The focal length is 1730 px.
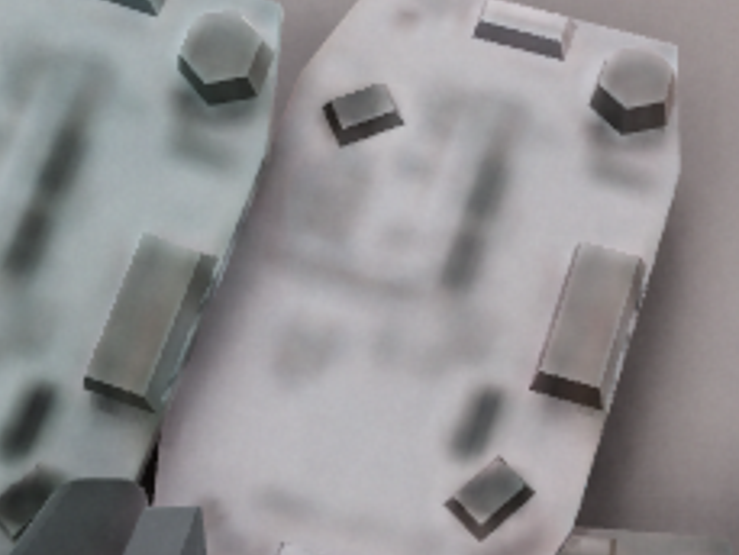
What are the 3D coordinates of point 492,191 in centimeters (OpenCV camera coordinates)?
(0.6, -0.4, 7.8)

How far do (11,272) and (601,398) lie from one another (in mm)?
25

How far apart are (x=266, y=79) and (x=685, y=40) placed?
0.076 ft

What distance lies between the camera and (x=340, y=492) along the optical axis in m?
0.072

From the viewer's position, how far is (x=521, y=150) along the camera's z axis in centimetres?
7.9

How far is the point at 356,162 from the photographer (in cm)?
7.9

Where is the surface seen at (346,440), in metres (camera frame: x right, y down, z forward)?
(-0.001, 0.007, 0.073)

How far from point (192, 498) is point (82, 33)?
0.068 ft

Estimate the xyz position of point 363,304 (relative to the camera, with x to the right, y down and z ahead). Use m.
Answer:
(0.000, 0.001, 0.076)

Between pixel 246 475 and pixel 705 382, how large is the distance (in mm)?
22

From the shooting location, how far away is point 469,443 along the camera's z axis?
0.073 metres

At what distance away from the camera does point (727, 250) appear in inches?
3.24

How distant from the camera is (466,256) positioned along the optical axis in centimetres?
7.6

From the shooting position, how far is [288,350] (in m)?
0.075

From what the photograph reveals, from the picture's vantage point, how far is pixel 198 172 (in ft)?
0.245

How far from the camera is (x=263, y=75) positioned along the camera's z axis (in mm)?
75
